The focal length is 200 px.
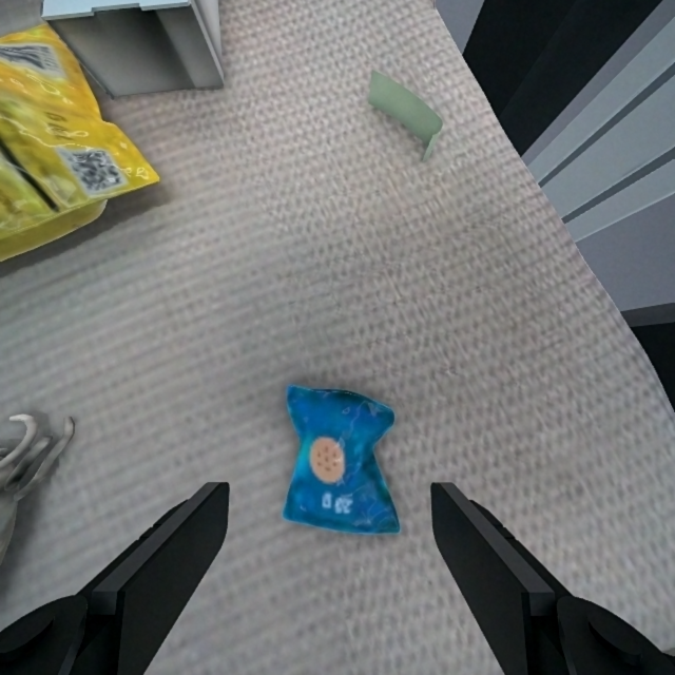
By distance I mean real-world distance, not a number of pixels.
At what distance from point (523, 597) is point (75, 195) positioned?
10.32 inches

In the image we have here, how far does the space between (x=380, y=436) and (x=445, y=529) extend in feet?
0.195

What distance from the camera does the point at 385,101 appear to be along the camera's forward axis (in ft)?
0.506

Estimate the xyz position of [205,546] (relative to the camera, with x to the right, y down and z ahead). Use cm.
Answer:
(-4.2, 6.6, 6.1)

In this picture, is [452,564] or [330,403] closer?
[452,564]

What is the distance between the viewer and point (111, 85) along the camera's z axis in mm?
157

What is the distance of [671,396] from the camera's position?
0.232 m

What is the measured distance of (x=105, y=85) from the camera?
0.156 metres

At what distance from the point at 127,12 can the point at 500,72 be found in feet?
1.481

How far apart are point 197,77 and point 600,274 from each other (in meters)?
1.472

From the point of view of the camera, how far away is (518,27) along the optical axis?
25.8 centimetres

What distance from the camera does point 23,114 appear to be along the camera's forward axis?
0.381ft

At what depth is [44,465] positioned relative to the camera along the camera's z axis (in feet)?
0.414

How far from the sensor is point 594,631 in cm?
3.1

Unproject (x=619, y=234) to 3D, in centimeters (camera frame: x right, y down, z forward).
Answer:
(128.8, -46.9, 89.1)

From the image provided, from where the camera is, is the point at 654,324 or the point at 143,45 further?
the point at 654,324
